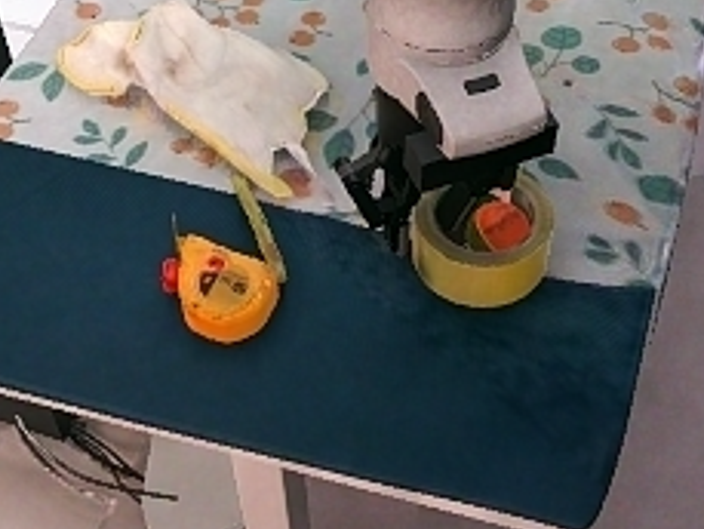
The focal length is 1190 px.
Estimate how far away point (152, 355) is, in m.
0.865
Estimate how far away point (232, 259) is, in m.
0.875
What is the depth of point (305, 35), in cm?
108.1
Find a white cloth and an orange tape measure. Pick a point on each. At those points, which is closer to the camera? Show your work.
White cloth: at (250, 87), depth ≈ 101.3 cm
Orange tape measure: at (238, 293), depth ≈ 85.6 cm
Comparison: 85.6 < 101.3
Answer: orange tape measure
